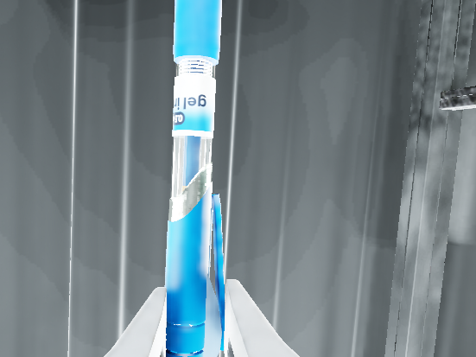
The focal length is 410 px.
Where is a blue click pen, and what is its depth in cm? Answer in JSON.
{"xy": [201, 344], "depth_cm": 10.9}
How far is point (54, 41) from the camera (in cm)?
110.3
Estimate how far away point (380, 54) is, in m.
1.06
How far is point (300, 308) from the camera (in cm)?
116.4
